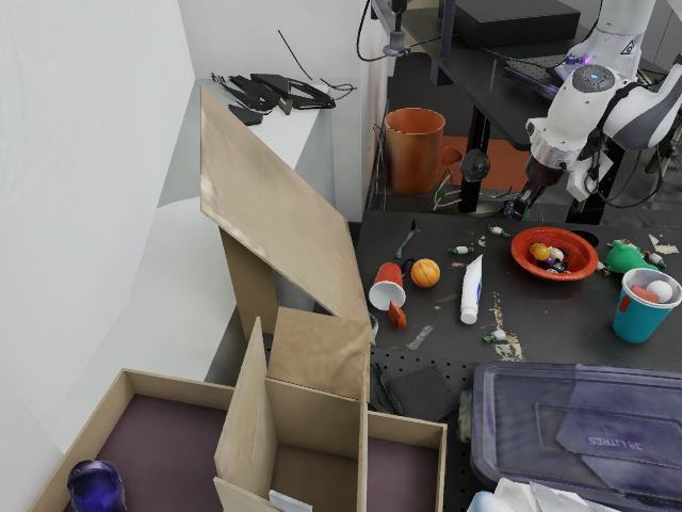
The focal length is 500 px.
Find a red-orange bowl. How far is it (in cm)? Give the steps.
Position in the image: (586, 259)
Endpoints: (512, 254), (596, 254)
Apparent span = 596 − 512 = 84 px
Actual span ≈ 17.6 cm
Distance from the camera = focal length × actual span ÷ apparent span = 500 × 17.6 ÷ 84 = 104.8 cm
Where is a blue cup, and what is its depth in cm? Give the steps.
Position in the image: (643, 325)
Endpoints: (641, 342), (656, 271)
Apparent span = √((656 − 641)² + (342 − 271)²) = 73 px
Actual span ≈ 13.5 cm
Distance from the camera = focal length × actual span ÷ apparent span = 500 × 13.5 ÷ 73 = 92.5 cm
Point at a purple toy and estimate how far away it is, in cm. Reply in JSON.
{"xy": [86, 477], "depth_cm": 49.7}
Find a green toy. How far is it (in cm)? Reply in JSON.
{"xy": [621, 253], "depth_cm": 105.5}
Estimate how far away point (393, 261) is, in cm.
113.9
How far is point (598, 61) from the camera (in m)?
1.236
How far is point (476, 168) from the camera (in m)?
1.582
